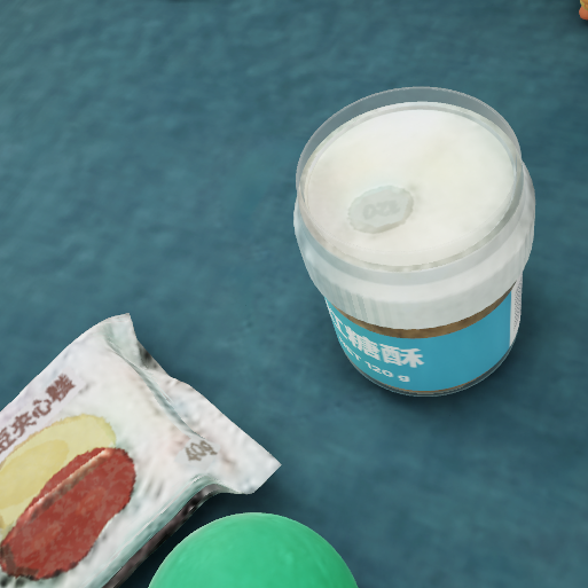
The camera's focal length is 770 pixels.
**Question:** Pixel column 289, row 559 vs the white snack packet near column 115, row 444: is the first one farther from the camera? Reply YES or NO.
**Answer:** NO.

**Question:** What distance separates pixel column 517, row 307 from the camera?
**Answer:** 0.259 meters.

**Question:** Estimate how far from the lens pixel column 164, row 572 is.
**Answer:** 0.208 meters.

